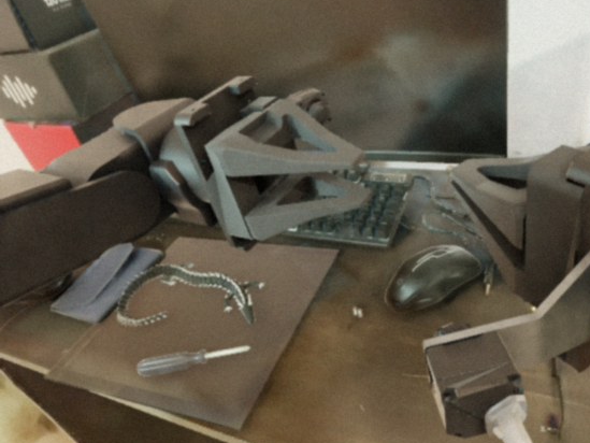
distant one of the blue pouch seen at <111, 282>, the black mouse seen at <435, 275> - The blue pouch
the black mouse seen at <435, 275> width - 2.5 inches
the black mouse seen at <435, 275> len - 4.8 inches
